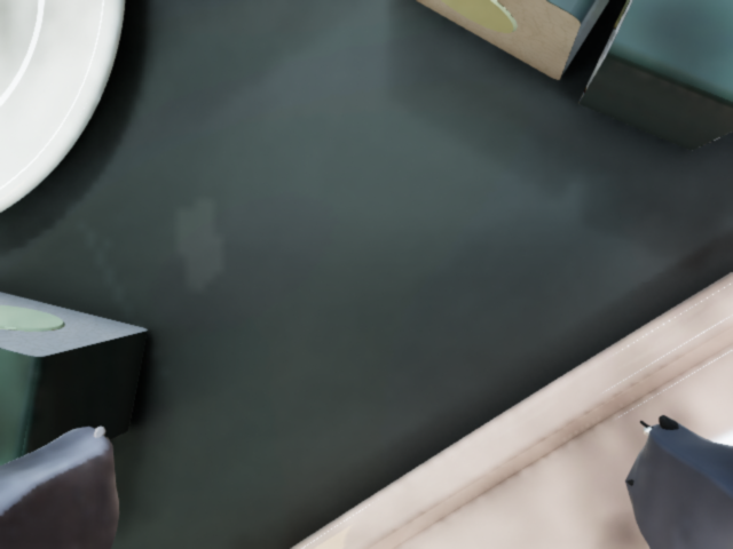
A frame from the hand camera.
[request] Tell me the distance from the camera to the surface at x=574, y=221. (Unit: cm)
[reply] 13.1 centimeters
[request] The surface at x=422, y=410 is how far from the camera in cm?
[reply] 13.7 centimeters
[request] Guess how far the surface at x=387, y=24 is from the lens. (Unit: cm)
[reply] 13.5 centimeters
